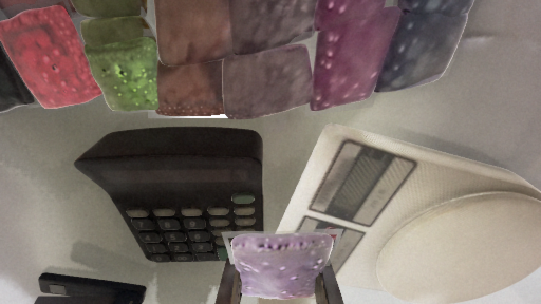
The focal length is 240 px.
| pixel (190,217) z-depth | 197 mm |
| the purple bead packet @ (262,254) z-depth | 95 mm |
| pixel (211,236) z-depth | 217 mm |
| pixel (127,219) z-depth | 199 mm |
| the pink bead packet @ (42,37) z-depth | 131 mm |
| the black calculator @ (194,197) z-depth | 185 mm |
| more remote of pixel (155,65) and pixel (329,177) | Pixel (329,177) |
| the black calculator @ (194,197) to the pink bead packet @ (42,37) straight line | 129 mm |
